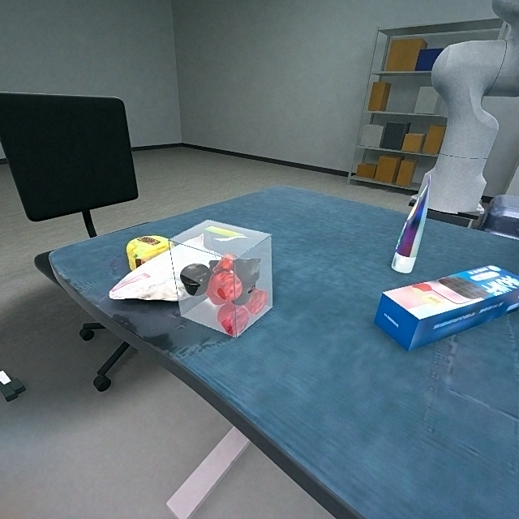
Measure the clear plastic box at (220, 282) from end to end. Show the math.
True size ≈ 13.0 cm
Opposite edges: (219, 222), (221, 332)
Apparent size = sqrt((221 - 219)^2 + (332 - 222)^2) = 110 px
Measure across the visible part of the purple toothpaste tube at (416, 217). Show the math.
True size ≈ 12.7 cm
Opposite edges: (404, 256), (430, 178)
Apparent size = sqrt((430 - 404)^2 + (256 - 178)^2) = 82 px
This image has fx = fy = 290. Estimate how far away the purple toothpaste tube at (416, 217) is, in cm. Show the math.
Depth = focal length * true size / apparent size = 290 * 12.7 / 82 = 44.9 cm
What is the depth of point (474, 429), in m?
0.256
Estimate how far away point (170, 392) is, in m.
1.110
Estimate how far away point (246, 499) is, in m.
0.823
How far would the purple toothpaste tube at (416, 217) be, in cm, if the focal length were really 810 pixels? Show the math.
Depth = focal length * true size / apparent size = 810 * 12.7 / 82 = 125.5 cm
